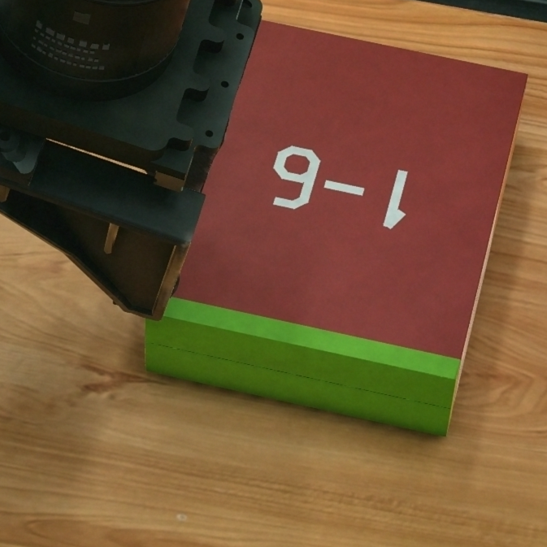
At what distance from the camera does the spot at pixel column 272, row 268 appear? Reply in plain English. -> The spot at pixel column 272, row 268 has a depth from the camera of 32.5 inches.
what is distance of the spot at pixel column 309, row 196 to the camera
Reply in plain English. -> The z-distance from the camera to the spot at pixel column 309, row 196 is 33.3 inches.
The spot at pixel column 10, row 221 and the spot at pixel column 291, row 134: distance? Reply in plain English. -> The straight-line distance between the spot at pixel column 10, row 221 and the spot at pixel column 291, row 134 is 4.3 inches.
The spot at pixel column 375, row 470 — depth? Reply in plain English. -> The spot at pixel column 375, row 470 is at a depth of 32.4 inches.
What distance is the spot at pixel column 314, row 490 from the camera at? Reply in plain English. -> As far as I can tell, the spot at pixel column 314, row 490 is 32.2 inches from the camera.
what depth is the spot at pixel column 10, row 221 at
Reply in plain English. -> Seen from the camera, the spot at pixel column 10, row 221 lies at a depth of 34.7 inches.
